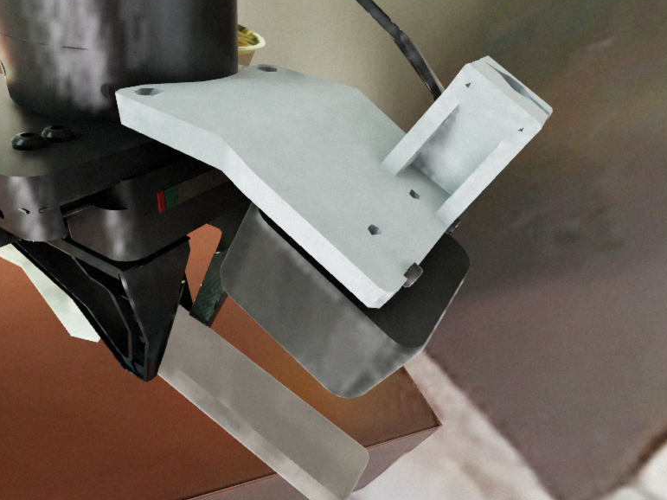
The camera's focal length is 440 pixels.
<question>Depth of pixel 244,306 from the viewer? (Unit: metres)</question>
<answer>Maybe 0.091 m.</answer>
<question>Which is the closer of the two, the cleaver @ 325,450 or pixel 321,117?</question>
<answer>The nearer one is pixel 321,117.</answer>
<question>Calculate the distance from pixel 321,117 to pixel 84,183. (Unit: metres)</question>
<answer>roughly 0.049 m</answer>
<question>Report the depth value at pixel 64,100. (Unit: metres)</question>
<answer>Around 0.097 m.</answer>
